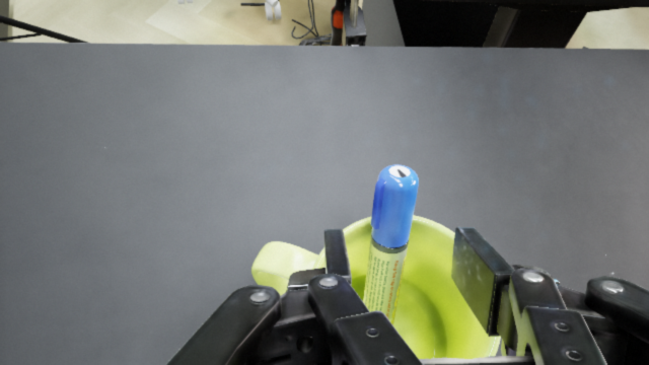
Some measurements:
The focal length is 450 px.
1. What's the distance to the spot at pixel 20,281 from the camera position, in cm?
29.8
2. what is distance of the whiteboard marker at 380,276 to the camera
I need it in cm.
21.8
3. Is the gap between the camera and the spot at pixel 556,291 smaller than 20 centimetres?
yes
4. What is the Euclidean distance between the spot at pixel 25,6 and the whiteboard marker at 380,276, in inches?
69.1
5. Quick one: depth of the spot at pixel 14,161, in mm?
343
